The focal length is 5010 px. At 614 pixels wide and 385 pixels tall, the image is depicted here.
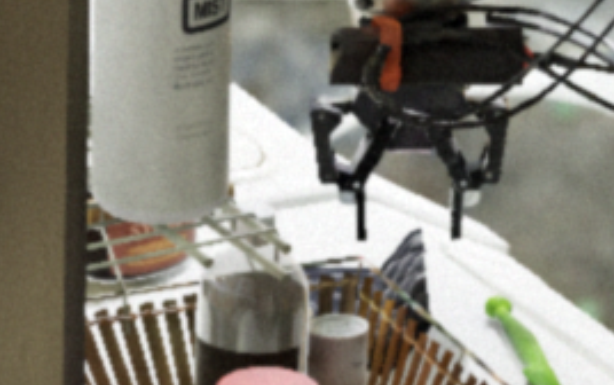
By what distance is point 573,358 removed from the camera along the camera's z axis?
3.506m

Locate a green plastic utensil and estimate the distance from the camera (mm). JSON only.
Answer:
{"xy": [546, 381], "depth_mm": 3438}

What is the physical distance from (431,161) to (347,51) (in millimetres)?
910

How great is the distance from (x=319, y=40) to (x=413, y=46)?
0.946m

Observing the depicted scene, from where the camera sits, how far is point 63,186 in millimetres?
2413

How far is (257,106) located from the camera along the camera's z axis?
390.0 centimetres

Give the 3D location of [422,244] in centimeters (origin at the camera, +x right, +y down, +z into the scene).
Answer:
(8.3, 3.7, 357.7)

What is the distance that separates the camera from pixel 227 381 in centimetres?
312.2

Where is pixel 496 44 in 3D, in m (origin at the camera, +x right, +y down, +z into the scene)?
(0.128, -0.100, 3.392)

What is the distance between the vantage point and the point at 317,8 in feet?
14.283

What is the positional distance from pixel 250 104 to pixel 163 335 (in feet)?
1.414

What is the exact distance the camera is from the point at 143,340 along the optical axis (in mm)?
3500

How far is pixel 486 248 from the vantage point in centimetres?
382.1

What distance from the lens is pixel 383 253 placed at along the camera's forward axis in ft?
12.001
